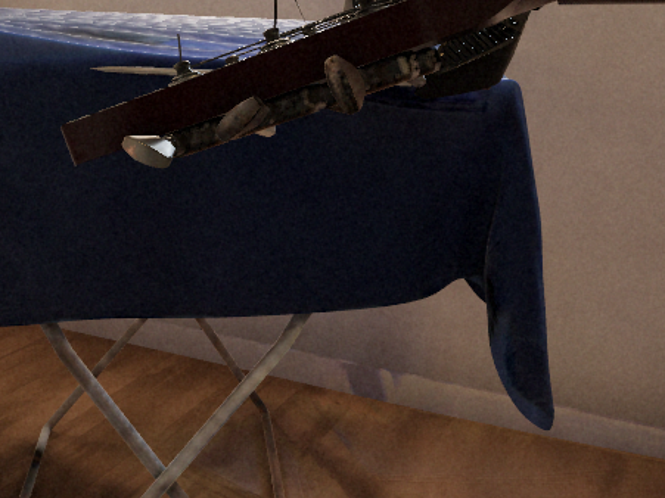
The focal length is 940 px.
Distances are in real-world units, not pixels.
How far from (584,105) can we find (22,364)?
137.2 centimetres

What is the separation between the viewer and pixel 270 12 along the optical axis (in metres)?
2.011

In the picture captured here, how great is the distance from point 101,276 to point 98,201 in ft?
0.278

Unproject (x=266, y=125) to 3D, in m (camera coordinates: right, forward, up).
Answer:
(-0.023, 0.325, 0.043)

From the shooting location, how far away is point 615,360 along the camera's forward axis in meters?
1.898

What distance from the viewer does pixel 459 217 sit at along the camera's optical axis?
1139 mm

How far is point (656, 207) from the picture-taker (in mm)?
1798

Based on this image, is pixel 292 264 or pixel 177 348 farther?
pixel 177 348

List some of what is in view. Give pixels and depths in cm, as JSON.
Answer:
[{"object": "wine red guitar", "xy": [397, 46], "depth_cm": 30.3}, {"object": "drying rack", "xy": [154, 492], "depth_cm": 113.2}]

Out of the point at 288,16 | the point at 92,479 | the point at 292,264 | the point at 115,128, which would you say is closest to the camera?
the point at 115,128

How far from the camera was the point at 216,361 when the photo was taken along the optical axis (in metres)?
2.258

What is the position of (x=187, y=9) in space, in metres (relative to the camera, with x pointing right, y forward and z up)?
(-0.319, 2.085, 0.530)

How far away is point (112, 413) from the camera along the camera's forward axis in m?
1.107

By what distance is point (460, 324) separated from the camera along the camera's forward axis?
2.009m

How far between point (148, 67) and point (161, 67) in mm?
14

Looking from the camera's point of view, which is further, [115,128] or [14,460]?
[14,460]

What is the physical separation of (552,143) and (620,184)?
6.01 inches

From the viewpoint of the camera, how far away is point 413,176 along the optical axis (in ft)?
3.601
